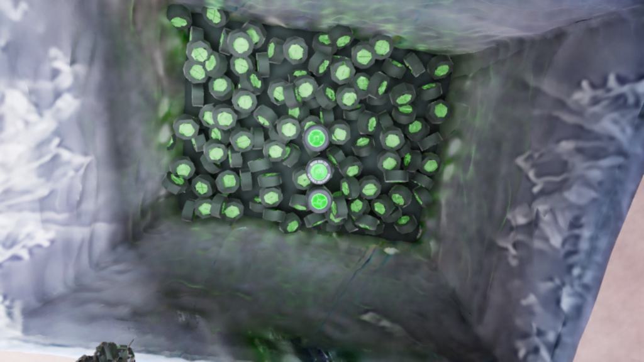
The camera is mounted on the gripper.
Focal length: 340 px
> How wide is the black tire located at (313,180) from the gripper's point of view, in millimetres?
Maybe 49 millimeters.
> How wide is the plain dark tire located at (327,139) from the gripper's point of view, in millimetres?
Maybe 50 millimeters.
> What is the depth value of the black tire located at (313,180), in millimetres?
It's roughly 637 millimeters from the lens.
> Estimate depth: the plain dark tire located at (327,139). (Unit: millimetres)
Its depth is about 623 millimeters.
